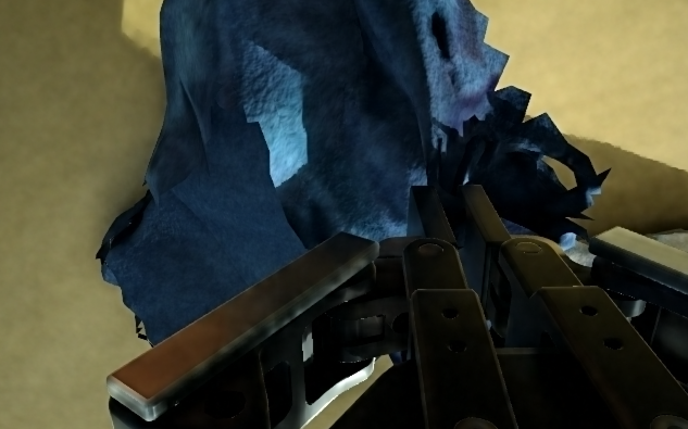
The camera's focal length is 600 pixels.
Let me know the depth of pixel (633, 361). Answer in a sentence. It's roughly 3.4 inches from the lens.
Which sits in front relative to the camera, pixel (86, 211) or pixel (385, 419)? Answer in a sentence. Pixel (385, 419) sits closer.
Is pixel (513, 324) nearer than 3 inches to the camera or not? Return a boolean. false
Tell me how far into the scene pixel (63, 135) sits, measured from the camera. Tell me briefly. Estimated at 12.5 inches.
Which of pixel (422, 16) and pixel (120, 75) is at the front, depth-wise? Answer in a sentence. Pretty sure it's pixel (422, 16).
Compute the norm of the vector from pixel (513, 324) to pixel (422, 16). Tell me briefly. 4.1 inches or so.
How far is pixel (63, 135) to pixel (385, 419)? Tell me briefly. Looks like 11.3 inches.
